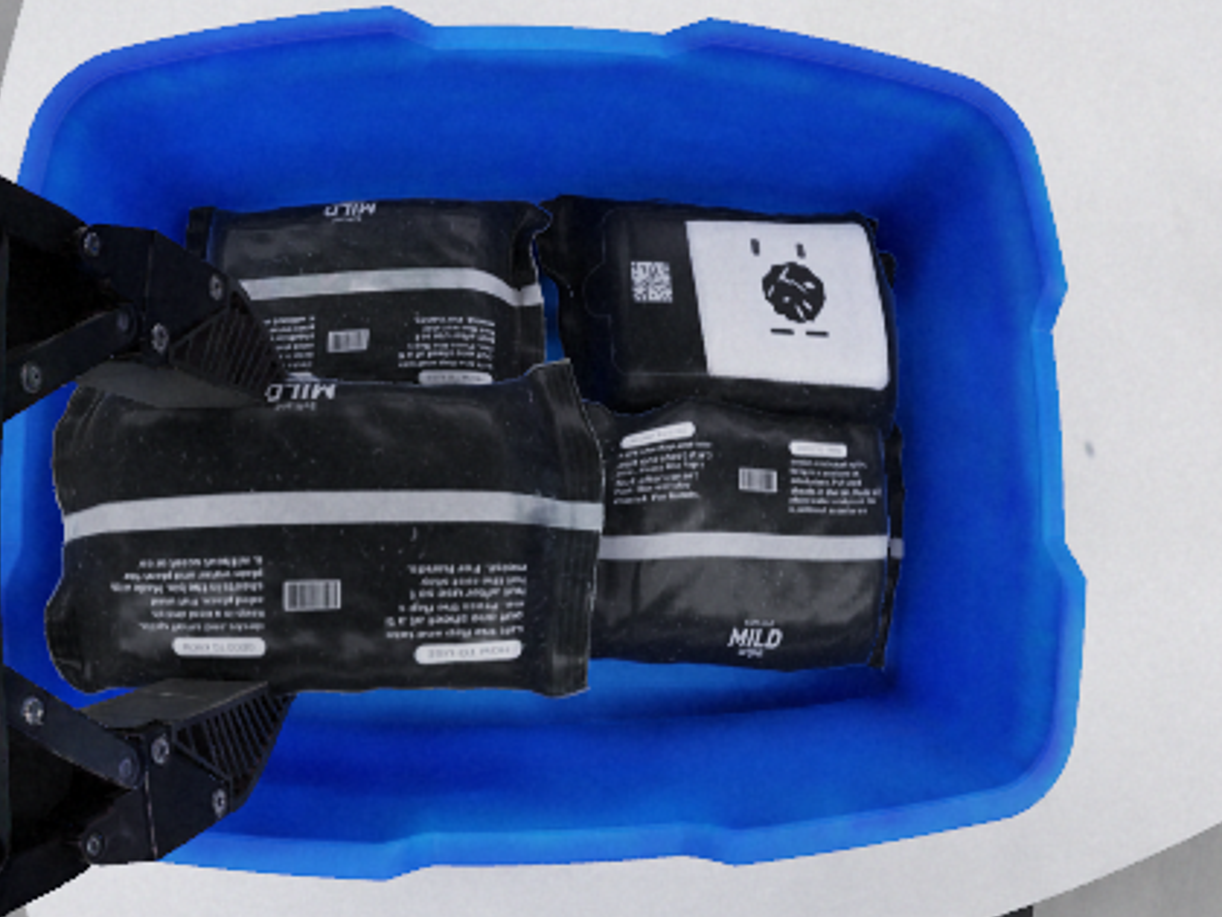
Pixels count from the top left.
the black packet located at x=484, y=513, width
Report lengths in millimetres. Write numbers in words.
Seventy-one millimetres.
